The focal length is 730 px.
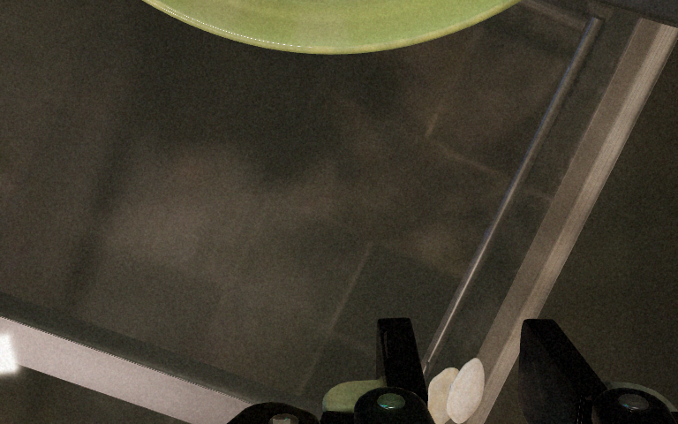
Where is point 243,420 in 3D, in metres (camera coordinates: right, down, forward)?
(-0.015, 0.033, 0.116)

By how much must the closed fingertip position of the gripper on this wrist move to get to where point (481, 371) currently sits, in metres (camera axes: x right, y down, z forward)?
(0.016, 0.017, 0.061)

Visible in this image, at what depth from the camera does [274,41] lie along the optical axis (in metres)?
0.182

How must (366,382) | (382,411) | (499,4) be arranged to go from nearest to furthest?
1. (382,411)
2. (366,382)
3. (499,4)

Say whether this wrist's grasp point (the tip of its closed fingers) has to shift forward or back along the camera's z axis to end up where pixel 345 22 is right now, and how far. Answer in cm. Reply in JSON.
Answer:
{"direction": "forward", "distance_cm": 2.3}

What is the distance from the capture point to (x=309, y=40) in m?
0.185

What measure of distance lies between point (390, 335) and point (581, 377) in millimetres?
39

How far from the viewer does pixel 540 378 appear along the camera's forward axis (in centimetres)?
15.1

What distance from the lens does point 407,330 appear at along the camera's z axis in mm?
157

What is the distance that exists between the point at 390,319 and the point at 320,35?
75 millimetres

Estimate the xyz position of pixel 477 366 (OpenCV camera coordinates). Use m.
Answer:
(0.043, 0.048, 0.228)

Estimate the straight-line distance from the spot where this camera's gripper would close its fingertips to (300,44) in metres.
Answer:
0.086

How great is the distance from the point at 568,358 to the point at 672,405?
0.067ft

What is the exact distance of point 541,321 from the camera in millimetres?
162

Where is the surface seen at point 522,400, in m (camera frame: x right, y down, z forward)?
(0.042, 0.043, 0.165)

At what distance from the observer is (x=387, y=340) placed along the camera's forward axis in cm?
15.3

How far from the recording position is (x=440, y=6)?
0.188m

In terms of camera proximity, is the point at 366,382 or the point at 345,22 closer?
the point at 366,382

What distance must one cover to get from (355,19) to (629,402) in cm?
11.6

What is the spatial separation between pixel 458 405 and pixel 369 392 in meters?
0.114

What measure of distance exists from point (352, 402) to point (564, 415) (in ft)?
0.133

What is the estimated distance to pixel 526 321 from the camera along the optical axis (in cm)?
16.2

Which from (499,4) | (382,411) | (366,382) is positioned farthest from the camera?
(499,4)

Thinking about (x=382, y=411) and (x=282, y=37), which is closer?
(x=382, y=411)

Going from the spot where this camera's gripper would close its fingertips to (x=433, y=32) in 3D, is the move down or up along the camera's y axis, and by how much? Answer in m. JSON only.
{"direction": "up", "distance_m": 0.078}

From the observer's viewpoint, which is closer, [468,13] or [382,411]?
[382,411]

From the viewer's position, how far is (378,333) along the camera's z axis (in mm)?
161
